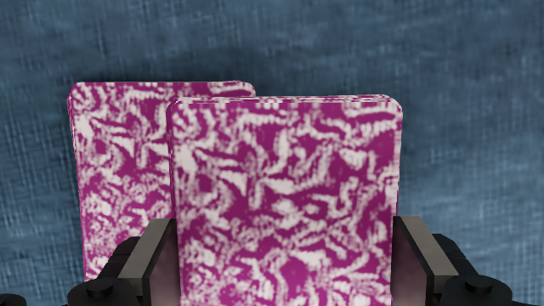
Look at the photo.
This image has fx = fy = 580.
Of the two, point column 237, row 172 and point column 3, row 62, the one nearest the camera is point column 237, row 172.
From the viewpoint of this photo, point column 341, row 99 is 143 millimetres away.
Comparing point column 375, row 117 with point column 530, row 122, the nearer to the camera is point column 375, row 117.
